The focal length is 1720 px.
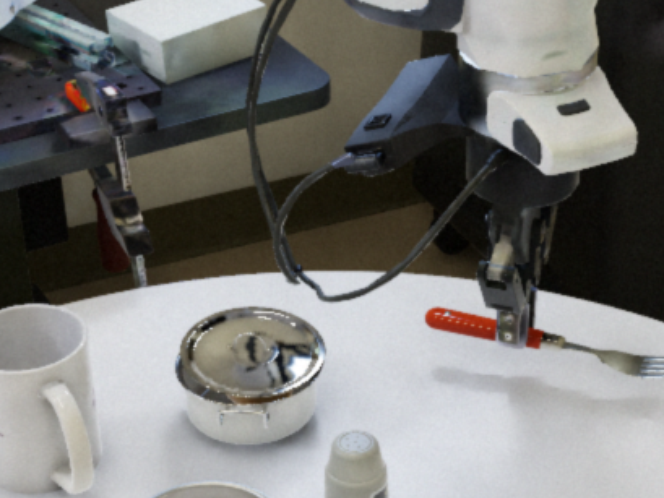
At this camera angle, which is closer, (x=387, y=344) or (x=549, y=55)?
(x=549, y=55)

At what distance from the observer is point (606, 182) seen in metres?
2.258

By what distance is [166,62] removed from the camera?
1.381m

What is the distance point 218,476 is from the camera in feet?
3.714

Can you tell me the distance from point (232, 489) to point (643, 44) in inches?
48.97

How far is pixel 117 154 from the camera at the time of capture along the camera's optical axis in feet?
4.247

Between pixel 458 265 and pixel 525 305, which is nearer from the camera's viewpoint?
pixel 525 305

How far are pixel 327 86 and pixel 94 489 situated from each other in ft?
1.369

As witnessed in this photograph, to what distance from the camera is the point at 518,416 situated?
118.1 centimetres

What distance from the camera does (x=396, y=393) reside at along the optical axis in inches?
47.55

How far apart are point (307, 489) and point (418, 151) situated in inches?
9.09

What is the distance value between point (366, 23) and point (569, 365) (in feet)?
5.261

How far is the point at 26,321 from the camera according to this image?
1.143m

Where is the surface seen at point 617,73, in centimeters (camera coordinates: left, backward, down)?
(-36.1, -217.7, -22.2)

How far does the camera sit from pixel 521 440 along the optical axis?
1157 millimetres

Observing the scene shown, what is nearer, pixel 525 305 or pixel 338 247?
pixel 525 305

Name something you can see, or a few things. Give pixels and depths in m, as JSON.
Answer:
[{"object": "fork", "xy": [539, 339], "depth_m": 1.202}, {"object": "white box", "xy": [179, 28], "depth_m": 1.390}, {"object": "white mug", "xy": [12, 425], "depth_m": 1.091}, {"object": "metal cookware", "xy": [219, 349], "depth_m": 1.171}]

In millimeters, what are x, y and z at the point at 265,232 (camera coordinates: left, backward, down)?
(111, -2869, -27)
